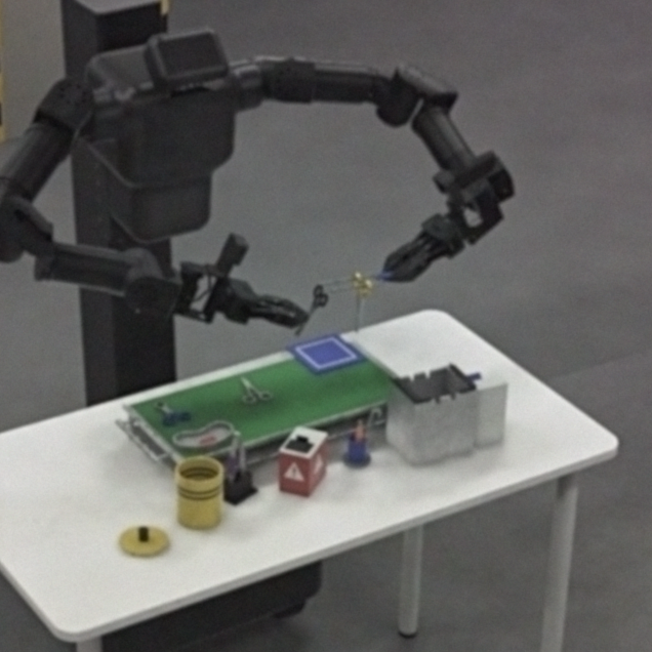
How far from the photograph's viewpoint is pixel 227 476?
4047mm

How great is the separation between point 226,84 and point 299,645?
136.5 cm

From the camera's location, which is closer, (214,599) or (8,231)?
(8,231)

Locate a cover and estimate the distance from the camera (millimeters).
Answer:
[147,536], 3835 millimeters

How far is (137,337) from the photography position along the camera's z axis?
4661 millimetres

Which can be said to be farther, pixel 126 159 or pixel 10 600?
pixel 10 600

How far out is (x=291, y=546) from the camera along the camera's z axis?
385.1 centimetres

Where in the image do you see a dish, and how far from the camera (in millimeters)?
(187, 444), 4004 millimeters

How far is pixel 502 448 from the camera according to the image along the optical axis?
13.629 feet

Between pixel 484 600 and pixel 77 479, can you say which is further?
pixel 484 600

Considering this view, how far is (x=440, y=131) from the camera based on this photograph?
4426 mm

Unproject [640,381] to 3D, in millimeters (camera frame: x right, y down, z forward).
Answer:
(866, 154, 5960)

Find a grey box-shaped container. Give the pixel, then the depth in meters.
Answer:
(451, 426), 4.084 meters

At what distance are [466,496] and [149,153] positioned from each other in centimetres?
91.7

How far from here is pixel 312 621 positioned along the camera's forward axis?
16.293ft

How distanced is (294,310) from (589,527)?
145.5cm

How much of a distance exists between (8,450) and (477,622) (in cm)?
136.9

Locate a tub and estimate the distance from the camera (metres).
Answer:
[204, 504], 3.861 metres

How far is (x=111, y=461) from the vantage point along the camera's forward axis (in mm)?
4081

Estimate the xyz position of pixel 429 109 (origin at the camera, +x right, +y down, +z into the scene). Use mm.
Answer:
(212, -447, 4460)

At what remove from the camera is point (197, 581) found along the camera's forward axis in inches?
147.72
